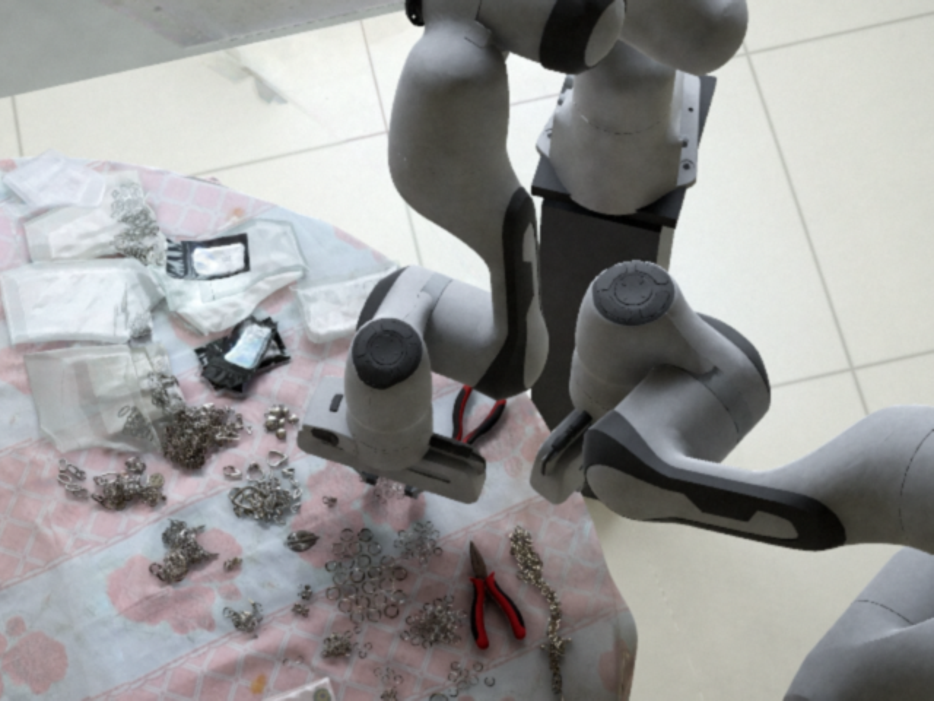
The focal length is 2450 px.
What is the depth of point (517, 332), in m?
2.38
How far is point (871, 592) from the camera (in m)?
2.15
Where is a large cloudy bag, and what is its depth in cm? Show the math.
Position in the image: (102, 386)
Opposite edges: (38, 415), (139, 391)
Span in pixels = √((139 - 38)² + (415 - 391)²) = 104 px
Physical span ≈ 11.7 cm
Depth = focal length · physical span / span in pixels = 2450 · 11.7 / 104 = 275.6 cm
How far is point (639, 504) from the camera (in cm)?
203.1
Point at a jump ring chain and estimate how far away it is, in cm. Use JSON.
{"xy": [523, 549], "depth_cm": 259.3}
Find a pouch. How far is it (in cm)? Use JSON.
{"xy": [244, 335], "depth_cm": 271.8}
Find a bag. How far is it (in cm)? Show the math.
Position in the image: (88, 190)
Opposite edges: (1, 178), (104, 178)
Span in pixels = 104 - 1 = 103 px
Physical span ≈ 12.1 cm
Depth = focal length · physical span / span in pixels = 2450 · 12.1 / 103 = 287.8 cm
